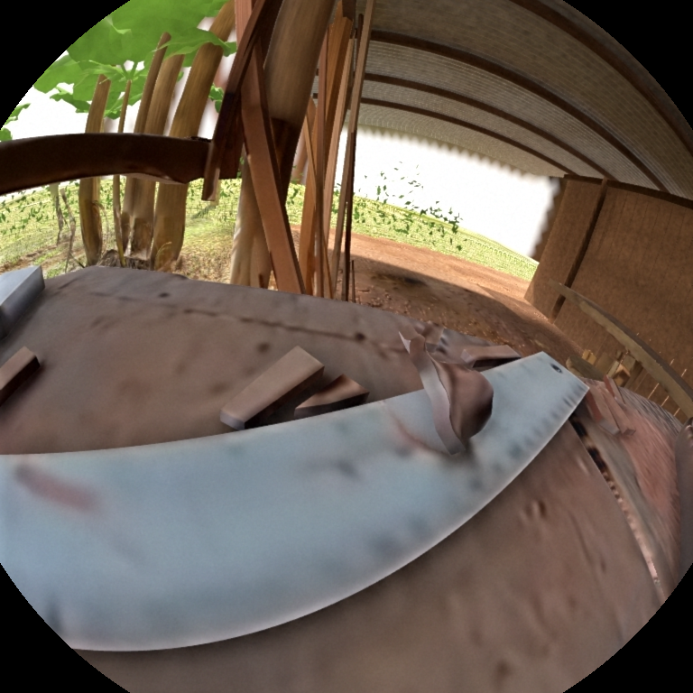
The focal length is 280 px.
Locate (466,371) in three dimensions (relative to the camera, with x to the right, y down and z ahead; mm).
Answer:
(33, 7, 74)

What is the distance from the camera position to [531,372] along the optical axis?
0.115m

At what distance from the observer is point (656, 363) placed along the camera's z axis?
24.49 inches

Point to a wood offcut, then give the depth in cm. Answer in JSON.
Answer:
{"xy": [264, 401], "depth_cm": 7.0}

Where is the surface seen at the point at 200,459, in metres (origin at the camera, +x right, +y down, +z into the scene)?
(-0.029, 0.022, 0.048)

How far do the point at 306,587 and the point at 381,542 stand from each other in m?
0.016

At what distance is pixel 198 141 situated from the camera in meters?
0.374

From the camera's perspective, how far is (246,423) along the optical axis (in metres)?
0.064

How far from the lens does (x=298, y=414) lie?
0.237ft

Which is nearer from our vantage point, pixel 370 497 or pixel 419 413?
pixel 370 497

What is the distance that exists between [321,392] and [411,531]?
0.044 m

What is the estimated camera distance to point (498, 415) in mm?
82

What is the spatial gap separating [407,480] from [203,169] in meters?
0.616

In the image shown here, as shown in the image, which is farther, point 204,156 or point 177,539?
point 204,156

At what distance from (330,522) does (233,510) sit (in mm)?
18

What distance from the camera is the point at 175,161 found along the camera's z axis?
342 millimetres

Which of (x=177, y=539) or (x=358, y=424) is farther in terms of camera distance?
(x=358, y=424)

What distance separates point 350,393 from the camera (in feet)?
0.264
